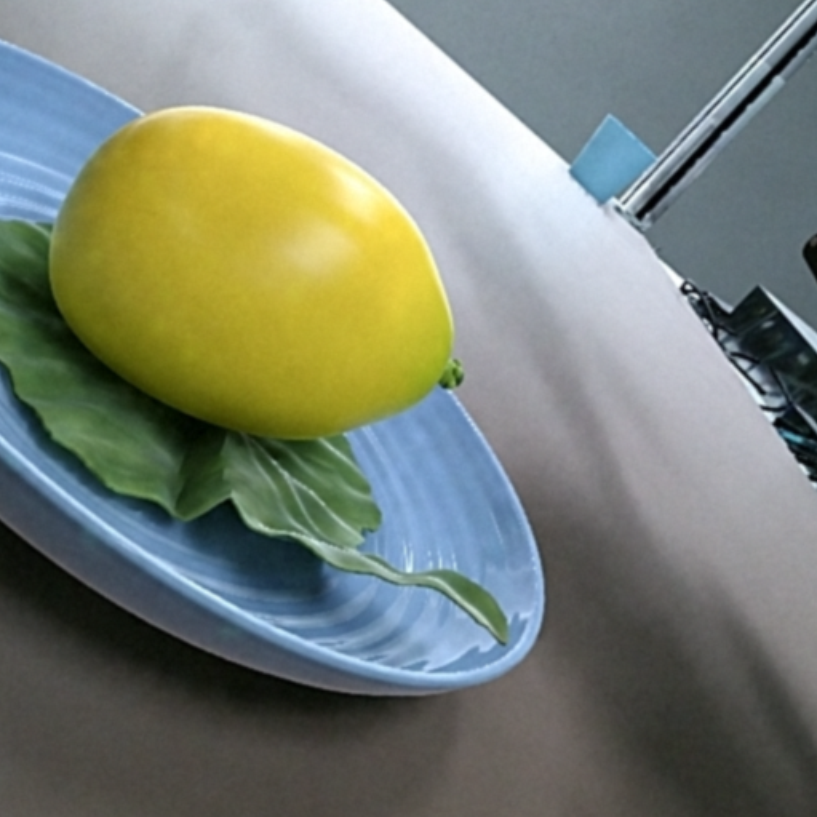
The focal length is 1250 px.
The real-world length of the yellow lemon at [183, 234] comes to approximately 10 centimeters.
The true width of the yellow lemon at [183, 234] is 6 centimeters.
